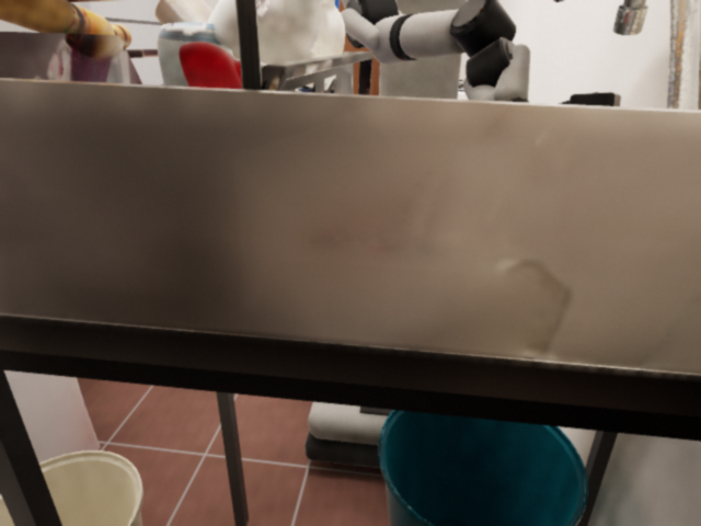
[INFO] pixel (533, 153) camera range: 24.7 cm
[INFO] farthest of pixel (169, 461) and pixel (345, 125): pixel (169, 461)
[INFO] depth of pixel (470, 521): 113.3 cm
[INFO] farther of pixel (678, 483) and pixel (249, 473): pixel (249, 473)
[INFO] pixel (593, 250) depth (from camera): 26.4 cm
[INFO] d(pixel (249, 473), pixel (678, 483)): 99.1 cm
[INFO] measured distance pixel (470, 521) to pixel (169, 461): 82.0 cm
[INFO] Euclidean pixel (345, 125)–pixel (593, 250): 15.5 cm
